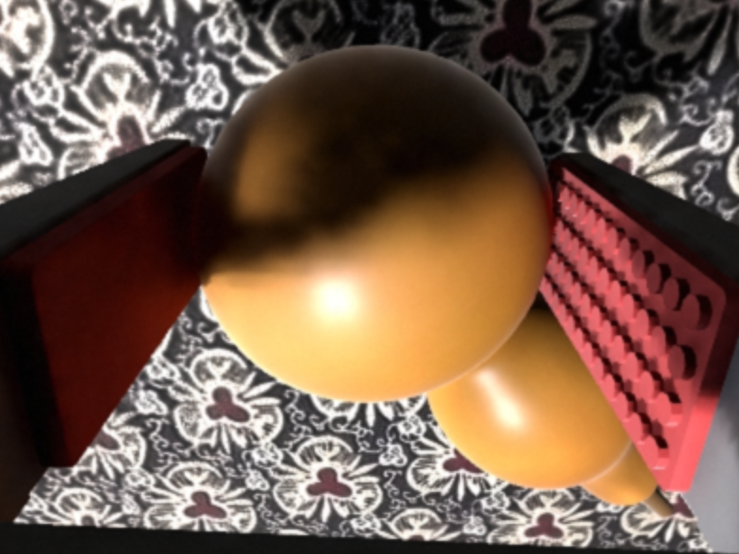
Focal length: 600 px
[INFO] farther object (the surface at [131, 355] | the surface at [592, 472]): surface at [592, 472]
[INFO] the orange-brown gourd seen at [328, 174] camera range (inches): 2.9
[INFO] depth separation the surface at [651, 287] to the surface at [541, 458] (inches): 1.9
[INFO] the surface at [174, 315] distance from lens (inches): 3.4
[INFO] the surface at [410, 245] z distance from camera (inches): 2.8
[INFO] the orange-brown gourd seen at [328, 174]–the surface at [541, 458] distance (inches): 2.7
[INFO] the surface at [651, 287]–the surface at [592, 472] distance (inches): 2.6
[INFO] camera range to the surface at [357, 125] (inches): 2.9
